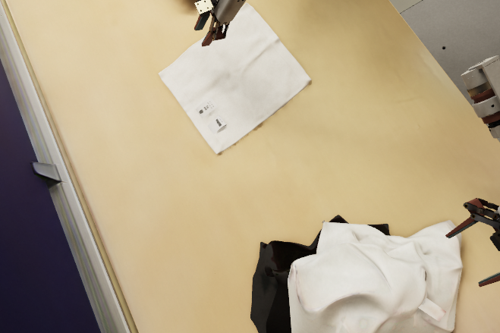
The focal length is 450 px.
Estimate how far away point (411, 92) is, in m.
1.039
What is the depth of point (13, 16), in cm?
136.4
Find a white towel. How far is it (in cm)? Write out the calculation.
Location: (216, 88)
Opposite edges: (187, 115), (281, 41)
Size in pixels = √((281 − 187)² + (115 − 41)²) = 120 px
Physical size ≈ 30.1 cm
Depth = focal length × physical size / size in pixels = 450 × 30.1 / 120 = 112.9 cm
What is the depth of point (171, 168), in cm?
112.7
